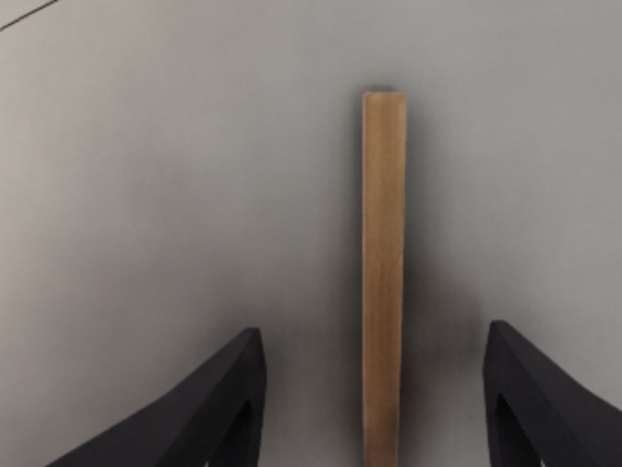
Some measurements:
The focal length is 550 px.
How far does the surface at (113, 344) lie from the point of view of this shot in millimeters? Digits only.
126

How far into the scene is the surface at (56, 239), counting from the camera in millimeters? Digits only.
120

How far away from the viewer does the surface at (164, 271) sit in millimeters? Digits only.
118

Depth of the surface at (162, 372) from the viewer in millimeters? Digits only.
126

Tell me: the surface at (216, 466) or the surface at (87, 300), which is nearer the camera?
surface at (216, 466)

